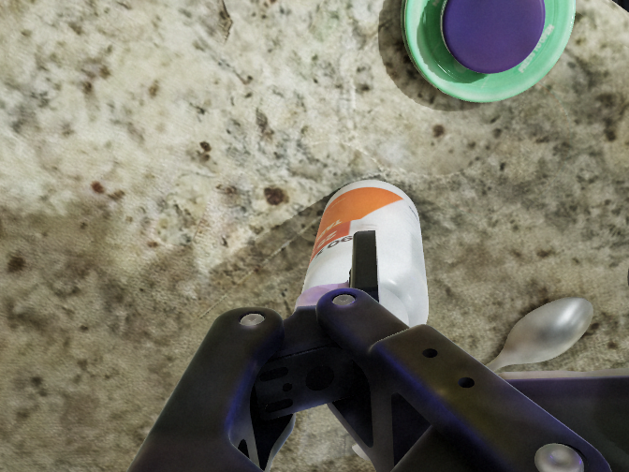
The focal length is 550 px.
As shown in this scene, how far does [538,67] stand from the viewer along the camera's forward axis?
8.92 inches

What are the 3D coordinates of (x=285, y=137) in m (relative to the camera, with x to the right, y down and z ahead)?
(-0.013, -0.048, 0.272)

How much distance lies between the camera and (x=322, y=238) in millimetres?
234

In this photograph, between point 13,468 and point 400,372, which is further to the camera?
point 13,468

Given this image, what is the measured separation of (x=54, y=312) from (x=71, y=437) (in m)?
0.10

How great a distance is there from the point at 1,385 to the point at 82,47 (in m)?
0.23

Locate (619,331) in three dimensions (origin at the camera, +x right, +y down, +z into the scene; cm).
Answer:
(17.3, 5.4, 29.6)

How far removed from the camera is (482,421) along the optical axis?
72 millimetres

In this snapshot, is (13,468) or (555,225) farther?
(13,468)

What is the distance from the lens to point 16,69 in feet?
0.90

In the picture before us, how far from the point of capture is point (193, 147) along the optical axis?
11.04 inches

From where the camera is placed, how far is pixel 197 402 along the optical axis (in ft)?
0.29

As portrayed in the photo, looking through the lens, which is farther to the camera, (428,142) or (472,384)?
(428,142)

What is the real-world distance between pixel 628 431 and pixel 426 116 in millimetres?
202

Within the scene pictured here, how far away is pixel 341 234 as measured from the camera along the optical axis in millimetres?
222

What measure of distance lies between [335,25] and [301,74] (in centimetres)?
2.7

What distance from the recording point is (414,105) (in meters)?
0.26
